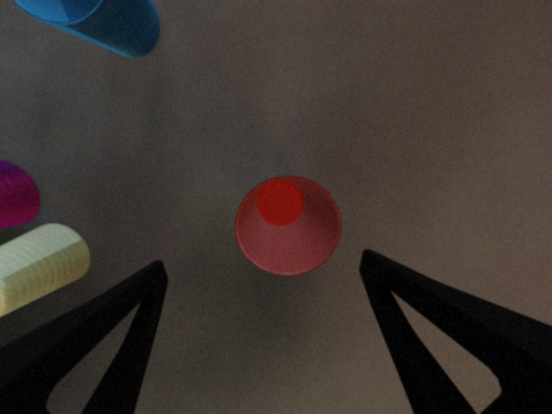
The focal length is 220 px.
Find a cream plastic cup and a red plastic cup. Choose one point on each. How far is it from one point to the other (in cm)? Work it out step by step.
Cream plastic cup: pixel (35, 257), depth ~ 21.4 cm
Red plastic cup: pixel (291, 232), depth ~ 22.3 cm
Offset across the image ~ 25.0 cm
Depth offset = 22.3 - 21.4 = 0.9 cm
Straight-line distance = sqrt(offset across the image**2 + depth offset**2) = sqrt(25.0**2 + 0.9**2) = 25.0 cm
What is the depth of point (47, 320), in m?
0.292
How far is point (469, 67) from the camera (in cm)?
20.0
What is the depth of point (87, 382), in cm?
31.5
